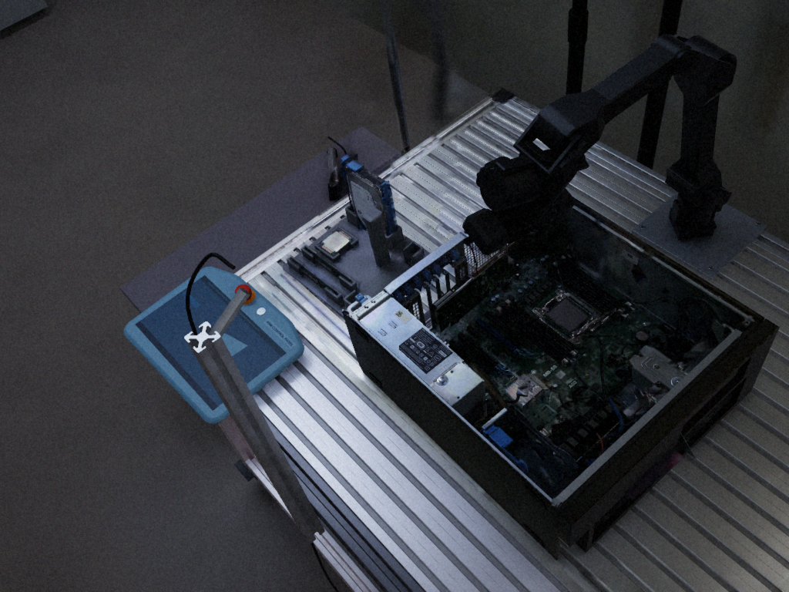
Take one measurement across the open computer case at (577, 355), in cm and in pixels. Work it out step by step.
Actual size ~ 48.8 cm
Opposite edges: (454, 235), (683, 458)
Apparent size = sqrt((683 - 454)**2 + (458 - 235)**2) = 320 px
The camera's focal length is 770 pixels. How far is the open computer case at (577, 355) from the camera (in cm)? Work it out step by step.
Distance from the camera = focal length * actual size / apparent size = 770 * 48.8 / 320 = 117.4 cm
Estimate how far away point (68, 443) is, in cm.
208.4
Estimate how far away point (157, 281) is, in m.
1.916
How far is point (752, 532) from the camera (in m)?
1.067
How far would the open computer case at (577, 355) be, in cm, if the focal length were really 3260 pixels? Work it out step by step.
Distance from the camera = focal length * actual size / apparent size = 3260 * 48.8 / 320 = 497.1 cm
